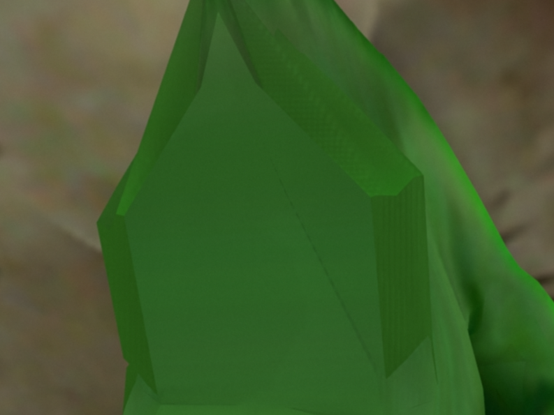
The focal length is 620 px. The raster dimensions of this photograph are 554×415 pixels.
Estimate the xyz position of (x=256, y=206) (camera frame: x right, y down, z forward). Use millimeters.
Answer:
(-2, 0, 54)

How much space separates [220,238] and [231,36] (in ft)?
0.06

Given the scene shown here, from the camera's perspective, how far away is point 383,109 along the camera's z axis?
0.08 m

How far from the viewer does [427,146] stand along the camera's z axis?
0.280 feet

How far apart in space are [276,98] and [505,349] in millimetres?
68

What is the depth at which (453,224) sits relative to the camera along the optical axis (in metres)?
0.09

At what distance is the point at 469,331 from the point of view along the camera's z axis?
0.301ft

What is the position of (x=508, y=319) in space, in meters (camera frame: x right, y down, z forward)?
(0.037, 0.018, 0.097)

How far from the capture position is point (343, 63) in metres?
0.07

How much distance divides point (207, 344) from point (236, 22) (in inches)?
1.15

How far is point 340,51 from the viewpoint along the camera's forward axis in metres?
0.07

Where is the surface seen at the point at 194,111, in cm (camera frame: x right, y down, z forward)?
(-0.7, -0.8, 5.2)

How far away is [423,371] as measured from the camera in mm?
60

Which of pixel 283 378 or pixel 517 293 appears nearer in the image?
pixel 283 378

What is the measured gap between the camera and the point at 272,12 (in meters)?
0.05

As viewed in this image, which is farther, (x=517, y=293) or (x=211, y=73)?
(x=517, y=293)

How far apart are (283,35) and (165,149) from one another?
0.01 metres

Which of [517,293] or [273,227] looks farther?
[517,293]

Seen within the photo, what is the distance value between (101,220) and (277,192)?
1.9 centimetres

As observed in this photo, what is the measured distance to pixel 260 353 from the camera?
5.8cm
